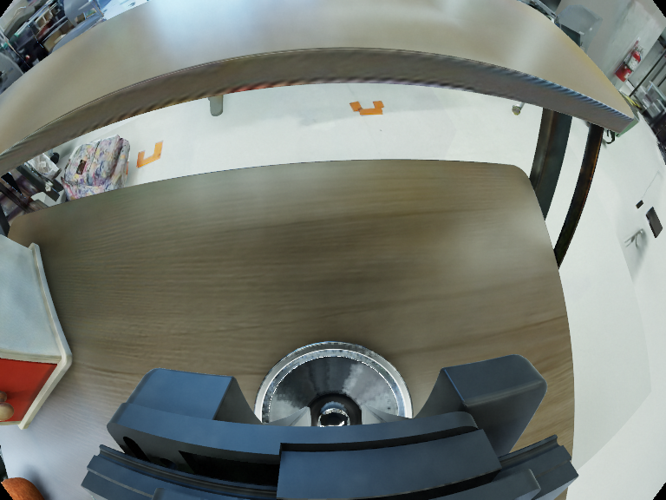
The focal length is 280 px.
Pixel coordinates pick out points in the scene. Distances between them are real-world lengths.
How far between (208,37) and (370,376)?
0.638 feet

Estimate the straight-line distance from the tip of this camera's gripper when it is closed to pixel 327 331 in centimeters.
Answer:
5.1

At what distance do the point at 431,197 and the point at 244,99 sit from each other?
1337 millimetres

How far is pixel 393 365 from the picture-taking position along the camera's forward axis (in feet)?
0.52

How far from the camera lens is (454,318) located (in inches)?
6.81

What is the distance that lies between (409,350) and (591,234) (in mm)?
1492

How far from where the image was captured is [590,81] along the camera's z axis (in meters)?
0.09

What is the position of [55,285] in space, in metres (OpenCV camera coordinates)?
(-0.267, 0.034, 0.172)

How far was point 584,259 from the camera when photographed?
0.93 metres

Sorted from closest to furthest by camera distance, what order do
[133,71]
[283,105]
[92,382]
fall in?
[133,71] < [92,382] < [283,105]

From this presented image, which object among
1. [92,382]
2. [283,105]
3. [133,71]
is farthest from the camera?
[283,105]

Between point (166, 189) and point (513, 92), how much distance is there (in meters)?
0.25

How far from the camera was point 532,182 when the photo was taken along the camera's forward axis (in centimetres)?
21.3

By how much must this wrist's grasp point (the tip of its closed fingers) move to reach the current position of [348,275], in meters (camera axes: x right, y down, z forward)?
(0.008, -0.074, 0.044)

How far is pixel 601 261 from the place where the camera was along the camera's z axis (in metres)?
0.93

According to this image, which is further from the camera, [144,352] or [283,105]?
[283,105]

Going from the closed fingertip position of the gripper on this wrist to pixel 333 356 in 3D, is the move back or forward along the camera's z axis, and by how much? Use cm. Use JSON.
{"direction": "forward", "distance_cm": 2.6}

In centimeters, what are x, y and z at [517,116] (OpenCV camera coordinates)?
(104.2, -75.3, 121.6)

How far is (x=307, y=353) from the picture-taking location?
16.1 centimetres

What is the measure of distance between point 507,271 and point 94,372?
33.6 cm

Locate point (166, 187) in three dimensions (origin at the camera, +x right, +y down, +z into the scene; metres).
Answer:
(-0.142, -0.053, 0.205)

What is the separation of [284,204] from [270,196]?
13 millimetres

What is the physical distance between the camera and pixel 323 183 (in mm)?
206

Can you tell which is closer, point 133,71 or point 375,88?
point 133,71

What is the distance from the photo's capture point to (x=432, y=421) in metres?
0.03

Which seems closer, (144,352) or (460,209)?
(144,352)

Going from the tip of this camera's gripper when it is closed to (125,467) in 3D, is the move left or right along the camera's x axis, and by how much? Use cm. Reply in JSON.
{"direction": "left", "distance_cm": 3.6}
